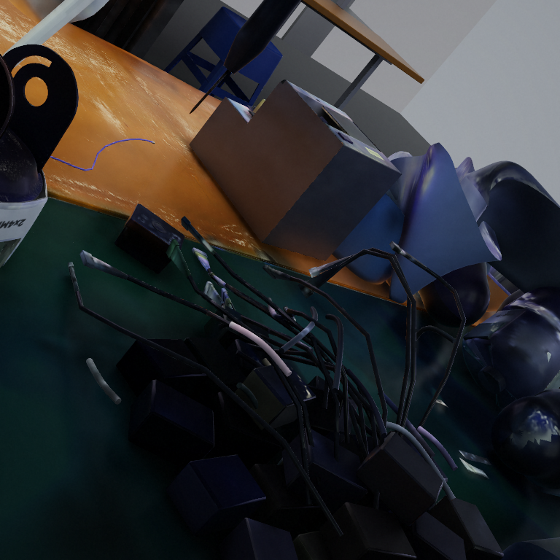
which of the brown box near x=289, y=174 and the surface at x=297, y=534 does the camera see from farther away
Checking the brown box near x=289, y=174 against the surface at x=297, y=534, the farther from the camera turns out to be the brown box near x=289, y=174.
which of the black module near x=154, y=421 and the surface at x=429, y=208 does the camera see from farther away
Checking the black module near x=154, y=421 against the surface at x=429, y=208, the farther from the camera turns out to be the surface at x=429, y=208.
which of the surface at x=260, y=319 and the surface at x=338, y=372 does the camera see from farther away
Checking the surface at x=260, y=319 against the surface at x=338, y=372, the farther from the camera turns out to be the surface at x=260, y=319.
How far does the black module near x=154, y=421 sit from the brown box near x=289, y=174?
A straight line from the brown box near x=289, y=174 to the black module near x=154, y=421 would be 0.480m long.
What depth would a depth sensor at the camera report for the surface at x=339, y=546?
Relative to the camera, the surface at x=339, y=546 sits at a depth of 0.550m.
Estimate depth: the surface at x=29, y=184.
From the viewpoint of this photo, the surface at x=29, y=184 is 0.581m away.
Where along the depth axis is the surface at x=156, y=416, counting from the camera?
Looking through the camera, the surface at x=156, y=416 is about 0.551m away.
